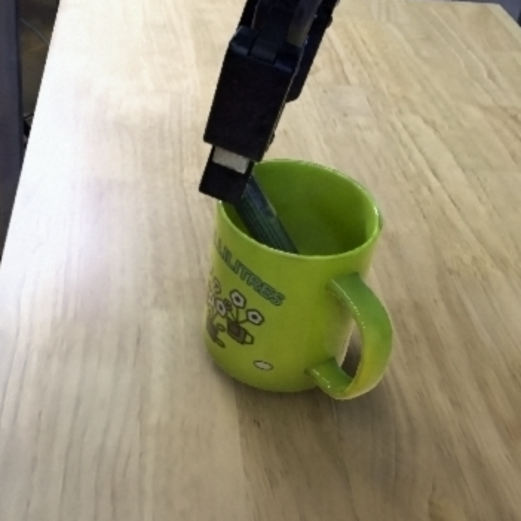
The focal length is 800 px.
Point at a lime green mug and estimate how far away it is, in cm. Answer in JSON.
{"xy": [269, 328], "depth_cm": 40.5}
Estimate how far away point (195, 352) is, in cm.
45.1
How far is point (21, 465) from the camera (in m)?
0.381
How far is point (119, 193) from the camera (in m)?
0.569
